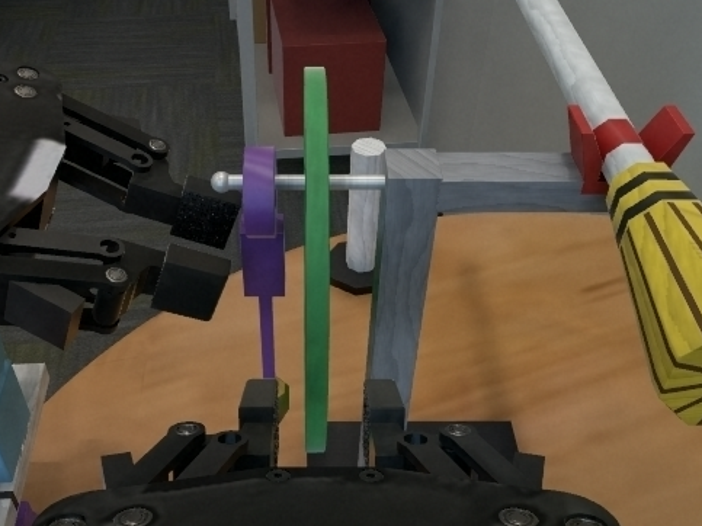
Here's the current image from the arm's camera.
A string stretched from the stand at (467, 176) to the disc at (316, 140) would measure 4 centimetres.
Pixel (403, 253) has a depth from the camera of 21 centimetres.
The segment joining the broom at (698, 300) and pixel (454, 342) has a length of 25 centimetres.
